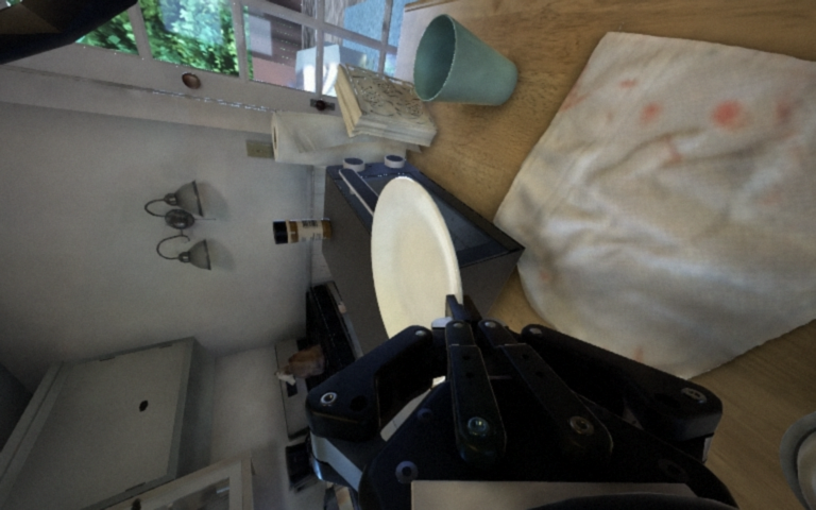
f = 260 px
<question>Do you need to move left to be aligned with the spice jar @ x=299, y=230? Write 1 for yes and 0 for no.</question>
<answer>1</answer>
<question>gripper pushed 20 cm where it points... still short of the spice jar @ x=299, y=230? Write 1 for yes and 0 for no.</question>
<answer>1</answer>
